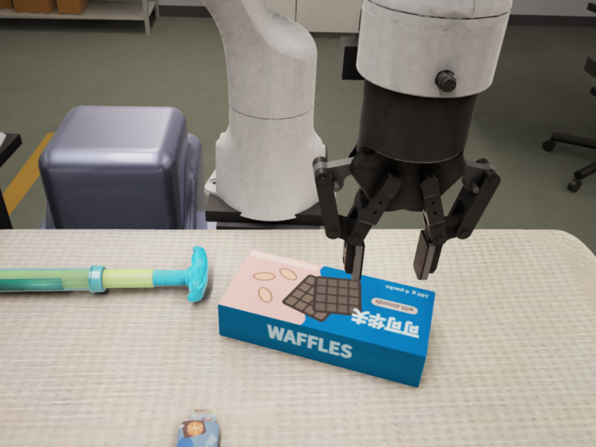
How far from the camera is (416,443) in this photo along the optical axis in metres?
0.488

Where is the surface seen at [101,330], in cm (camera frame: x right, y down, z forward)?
(-20.5, 11.2, 58.0)

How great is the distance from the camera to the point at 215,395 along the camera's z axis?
1.706 ft

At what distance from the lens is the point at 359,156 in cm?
38.8

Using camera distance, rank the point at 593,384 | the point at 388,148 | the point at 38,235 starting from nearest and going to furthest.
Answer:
the point at 388,148, the point at 593,384, the point at 38,235

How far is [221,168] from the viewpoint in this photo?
0.749 metres

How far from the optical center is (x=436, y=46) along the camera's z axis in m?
0.311

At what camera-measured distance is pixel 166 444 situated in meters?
0.477

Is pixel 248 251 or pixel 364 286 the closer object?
pixel 364 286

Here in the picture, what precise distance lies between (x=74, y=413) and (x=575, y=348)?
0.504 meters

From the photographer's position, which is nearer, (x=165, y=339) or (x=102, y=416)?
(x=102, y=416)

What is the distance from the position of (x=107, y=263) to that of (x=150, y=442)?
0.851ft

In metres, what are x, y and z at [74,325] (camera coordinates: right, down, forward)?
(-0.235, 0.107, 0.584)

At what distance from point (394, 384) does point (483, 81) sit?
1.041ft

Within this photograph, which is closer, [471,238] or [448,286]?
[448,286]

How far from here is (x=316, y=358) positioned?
556 millimetres

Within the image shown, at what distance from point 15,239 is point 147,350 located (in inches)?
10.66

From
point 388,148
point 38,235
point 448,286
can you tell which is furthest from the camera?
point 38,235

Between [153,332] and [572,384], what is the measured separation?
42.6 cm

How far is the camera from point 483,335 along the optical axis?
59.9 cm

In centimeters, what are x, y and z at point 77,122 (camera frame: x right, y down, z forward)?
(-36.3, -16.5, 91.2)

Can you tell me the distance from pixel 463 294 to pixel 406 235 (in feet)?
0.407

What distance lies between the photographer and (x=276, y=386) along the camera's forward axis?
20.93 inches
